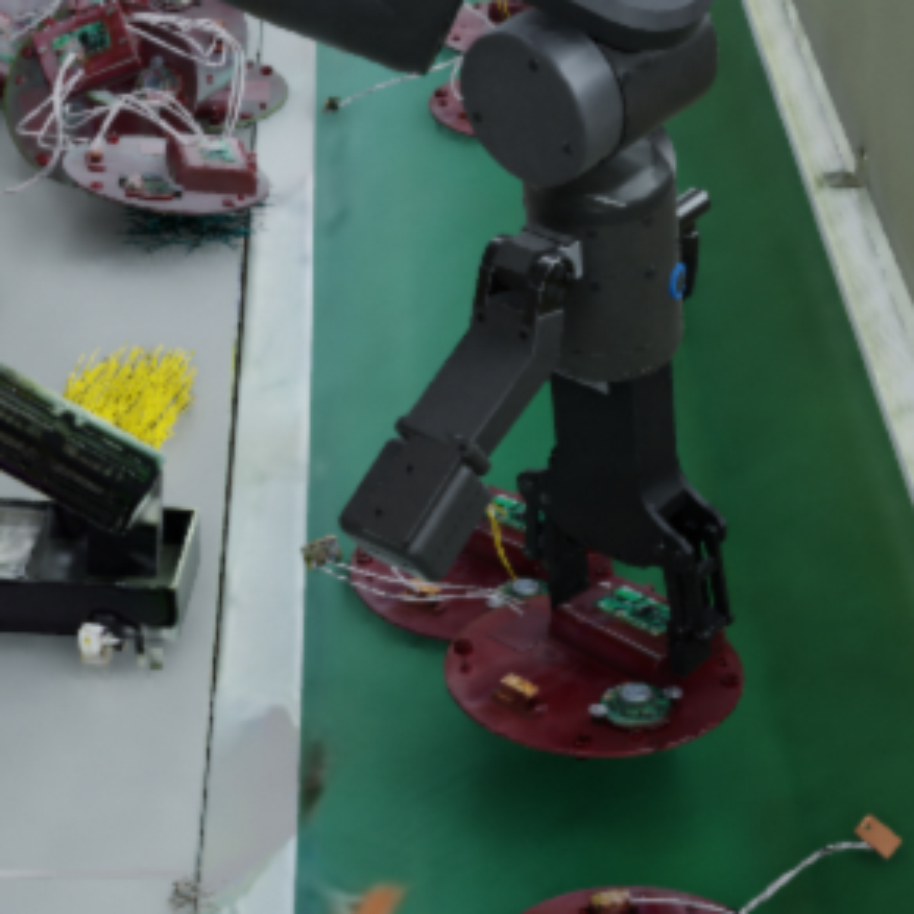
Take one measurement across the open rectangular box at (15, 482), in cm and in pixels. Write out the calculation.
Actual size ~ 12.0 cm
Edge pixels: (7, 631), (21, 372)
Size in pixels = sqrt((21 - 7)**2 + (631 - 372)**2) = 259 px
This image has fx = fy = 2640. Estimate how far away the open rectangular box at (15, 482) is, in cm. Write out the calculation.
Depth = focal length * actual size / size in pixels = 2640 * 12.0 / 259 = 122.3 cm
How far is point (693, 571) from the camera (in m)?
1.053
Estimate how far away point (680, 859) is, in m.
1.084
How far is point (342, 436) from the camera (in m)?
1.387
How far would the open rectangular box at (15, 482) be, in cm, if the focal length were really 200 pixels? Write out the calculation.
Depth = focal length * actual size / size in pixels = 200 * 12.0 / 259 = 9.3 cm
